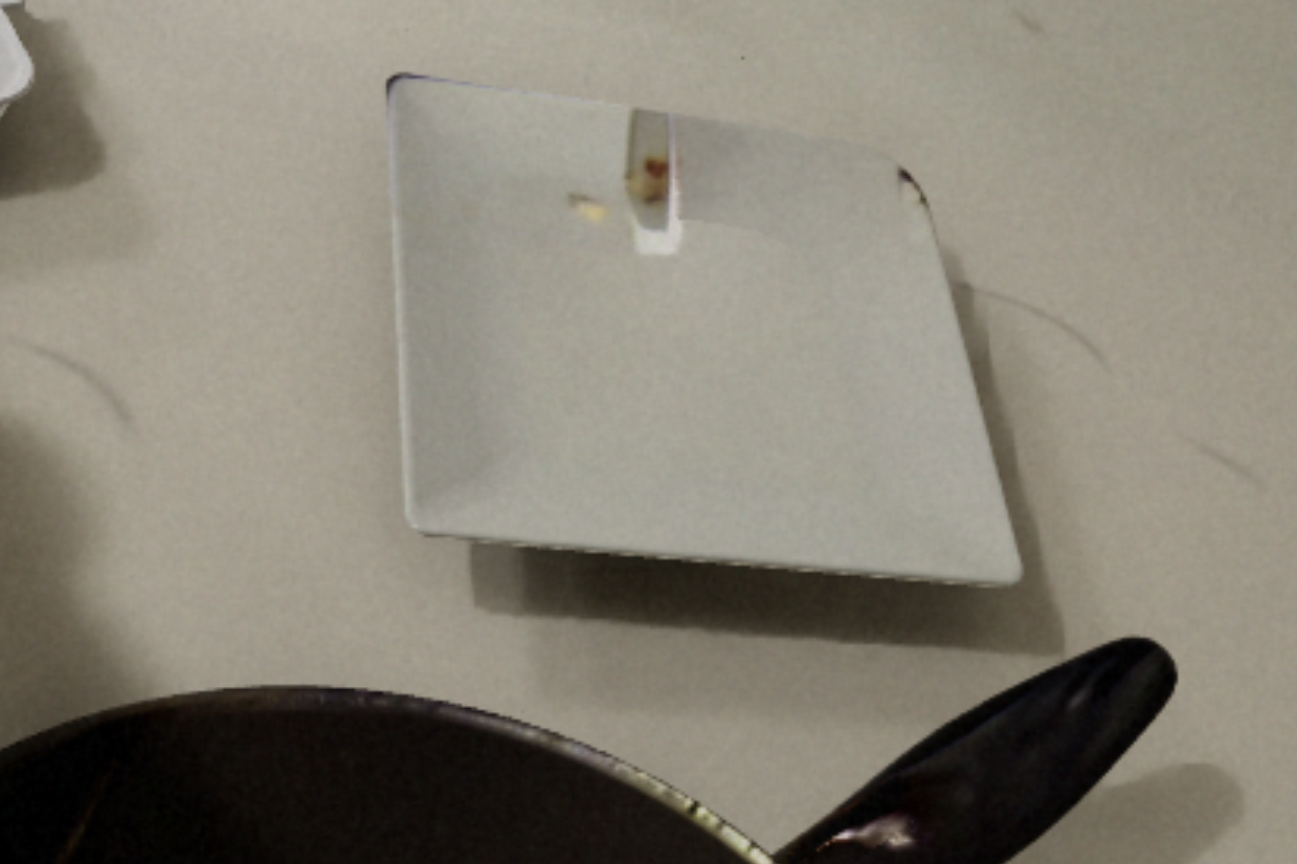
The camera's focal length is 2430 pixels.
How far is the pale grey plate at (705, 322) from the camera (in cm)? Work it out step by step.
Actual size ≈ 19.3 cm
Opposite edges: (395, 303), (966, 353)
Apparent size = √((966 - 395)² + (353 - 303)²) = 573 px
Distance from the camera = focal length · actual size / apparent size = 2430 · 19.3 / 573 = 81.8 cm
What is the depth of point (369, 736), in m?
0.639
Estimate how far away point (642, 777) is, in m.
0.645
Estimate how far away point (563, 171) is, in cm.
83.2
